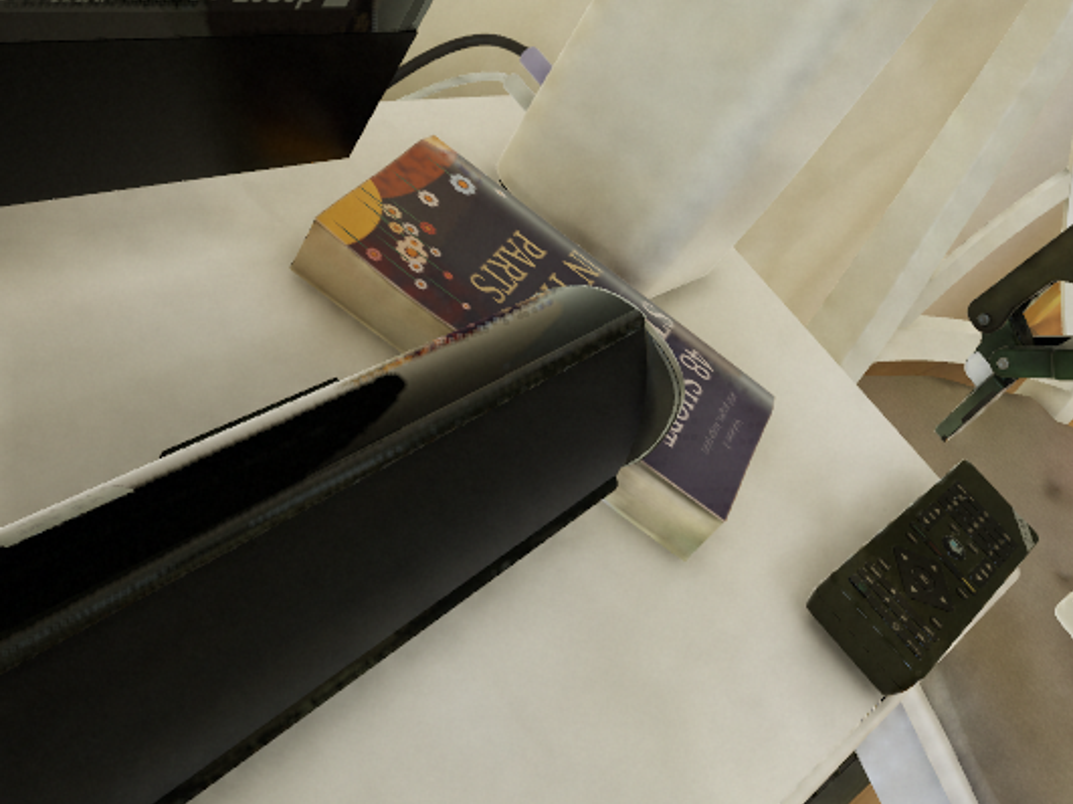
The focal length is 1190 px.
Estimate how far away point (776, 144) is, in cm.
50.7
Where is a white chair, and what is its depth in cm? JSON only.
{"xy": [942, 196], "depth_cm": 81.6}
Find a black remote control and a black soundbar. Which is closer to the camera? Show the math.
Black remote control: at (884, 627), depth ≈ 47.3 cm
Black soundbar: at (429, 475), depth ≈ 31.3 cm
Compare the depths: 31.3 < 47.3
Closer: black soundbar
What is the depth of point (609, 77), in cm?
51.0
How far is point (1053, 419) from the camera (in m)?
1.104
